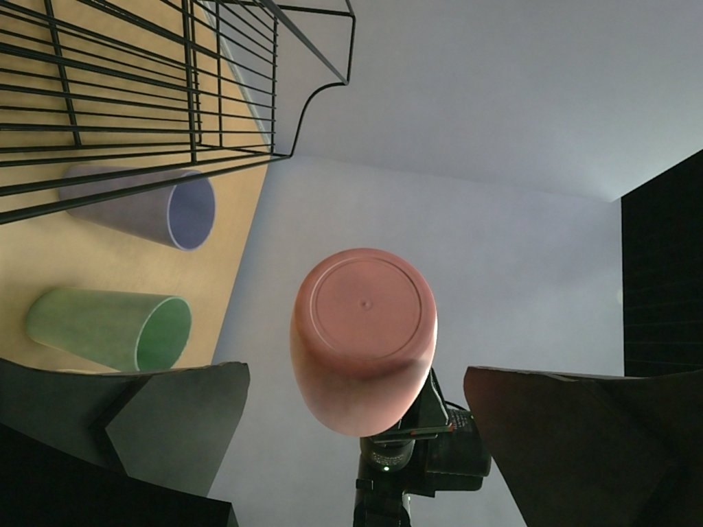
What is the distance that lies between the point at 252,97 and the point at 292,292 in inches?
18.50

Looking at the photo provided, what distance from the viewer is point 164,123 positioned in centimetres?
44.2

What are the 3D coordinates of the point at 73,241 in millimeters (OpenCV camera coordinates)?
(-306, -24, 340)

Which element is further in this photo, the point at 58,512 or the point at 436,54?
the point at 436,54

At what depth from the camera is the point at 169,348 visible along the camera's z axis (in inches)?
14.12

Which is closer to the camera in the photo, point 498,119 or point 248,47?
point 248,47

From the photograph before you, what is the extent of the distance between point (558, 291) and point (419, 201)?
418mm

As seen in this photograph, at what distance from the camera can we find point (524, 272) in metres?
0.791

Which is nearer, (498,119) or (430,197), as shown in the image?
(498,119)

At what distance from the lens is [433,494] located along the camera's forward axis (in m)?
0.298

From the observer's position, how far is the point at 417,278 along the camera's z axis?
121 millimetres

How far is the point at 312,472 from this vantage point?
2.281 feet

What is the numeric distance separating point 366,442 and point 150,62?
52.1 centimetres

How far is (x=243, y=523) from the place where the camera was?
674 millimetres

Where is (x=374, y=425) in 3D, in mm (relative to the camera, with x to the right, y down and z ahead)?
(11, 78, 148)

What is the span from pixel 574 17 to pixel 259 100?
1.943 feet

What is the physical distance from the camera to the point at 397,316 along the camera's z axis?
11.3 cm
